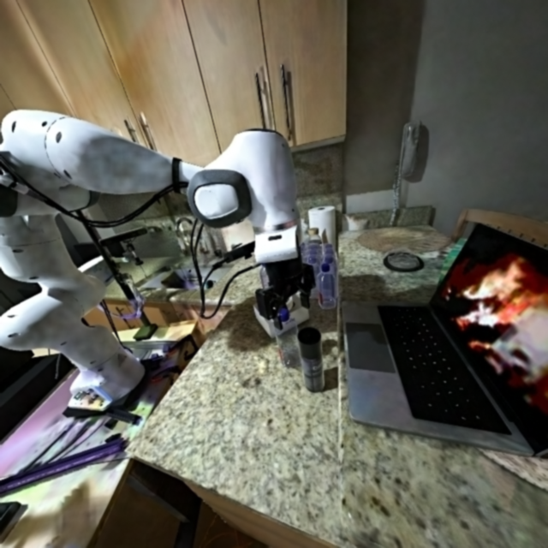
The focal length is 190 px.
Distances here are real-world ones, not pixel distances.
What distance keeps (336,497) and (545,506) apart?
0.256 m

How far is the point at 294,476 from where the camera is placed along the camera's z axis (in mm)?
351

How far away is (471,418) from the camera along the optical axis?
280 millimetres

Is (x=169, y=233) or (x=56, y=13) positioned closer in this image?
(x=56, y=13)

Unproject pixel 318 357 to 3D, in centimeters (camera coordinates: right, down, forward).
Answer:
(9.9, 18.5, 41.9)

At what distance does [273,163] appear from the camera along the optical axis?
26.3 centimetres

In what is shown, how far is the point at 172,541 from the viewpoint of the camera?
840 millimetres

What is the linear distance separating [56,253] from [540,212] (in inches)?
73.70

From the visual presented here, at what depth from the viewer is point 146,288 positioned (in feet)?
3.894

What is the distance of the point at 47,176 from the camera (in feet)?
1.089

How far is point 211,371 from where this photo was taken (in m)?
0.581

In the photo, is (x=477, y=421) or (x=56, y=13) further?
(x=56, y=13)

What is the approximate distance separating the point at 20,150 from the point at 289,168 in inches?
16.77

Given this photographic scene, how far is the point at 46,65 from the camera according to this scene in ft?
3.011

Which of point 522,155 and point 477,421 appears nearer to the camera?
point 477,421

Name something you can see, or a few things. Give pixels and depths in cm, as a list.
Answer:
- round woven placemat (536, 473): 23.2 cm
- clear bottle (328, 291): 70.0 cm
- cylindrical container (314, 367): 42.8 cm

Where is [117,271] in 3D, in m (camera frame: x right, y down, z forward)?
(-0.689, -0.009, 0.834)

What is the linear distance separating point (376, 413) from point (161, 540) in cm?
129.8
